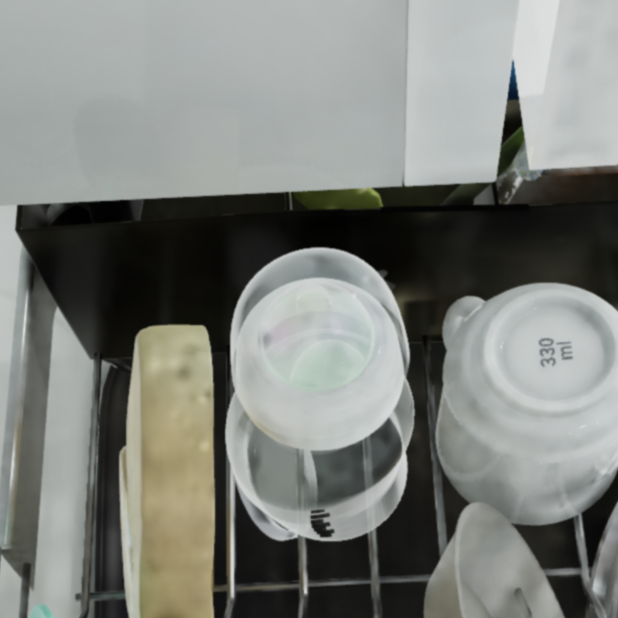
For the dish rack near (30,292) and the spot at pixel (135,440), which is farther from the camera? the dish rack near (30,292)
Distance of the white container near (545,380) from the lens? 19 inches
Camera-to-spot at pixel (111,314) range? 22 inches
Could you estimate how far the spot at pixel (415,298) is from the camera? 22 inches
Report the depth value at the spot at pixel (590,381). 19 inches
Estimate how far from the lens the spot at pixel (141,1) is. 8 inches
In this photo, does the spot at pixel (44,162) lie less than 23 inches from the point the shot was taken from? yes
